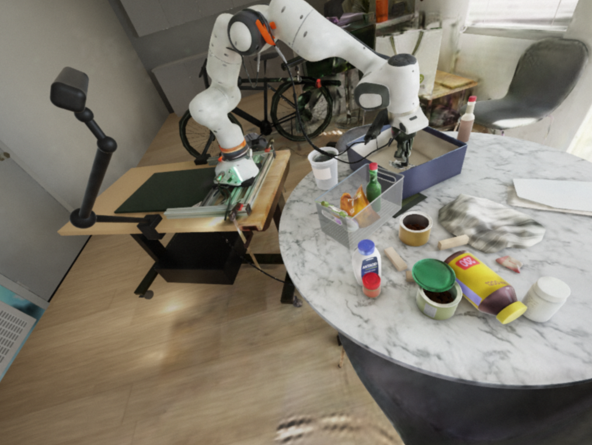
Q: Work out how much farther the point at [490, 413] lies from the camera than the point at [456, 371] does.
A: 13.0 centimeters.
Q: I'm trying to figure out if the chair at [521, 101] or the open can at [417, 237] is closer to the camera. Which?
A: The open can.
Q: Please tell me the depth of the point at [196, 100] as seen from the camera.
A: 89.6 centimeters.
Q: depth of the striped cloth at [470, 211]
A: 71.2 centimeters.
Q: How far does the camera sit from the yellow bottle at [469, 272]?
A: 55.6 centimeters.
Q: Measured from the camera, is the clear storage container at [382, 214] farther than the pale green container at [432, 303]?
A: Yes.
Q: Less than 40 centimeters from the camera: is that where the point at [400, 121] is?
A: No.
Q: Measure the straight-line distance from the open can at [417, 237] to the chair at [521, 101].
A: 180.3 centimeters.
